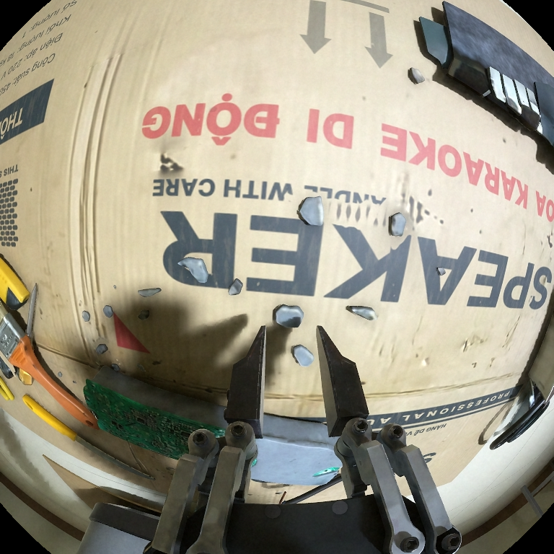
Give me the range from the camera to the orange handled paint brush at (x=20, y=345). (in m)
0.144m.
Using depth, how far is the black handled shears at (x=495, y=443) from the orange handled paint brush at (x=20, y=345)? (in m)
0.585m.
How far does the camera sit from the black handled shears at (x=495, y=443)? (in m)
0.185m.
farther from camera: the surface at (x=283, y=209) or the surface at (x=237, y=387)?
The surface at (x=283, y=209).
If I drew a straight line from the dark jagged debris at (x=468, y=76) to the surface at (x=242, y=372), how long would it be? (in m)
0.240m.
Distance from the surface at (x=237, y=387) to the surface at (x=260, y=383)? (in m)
0.009m.
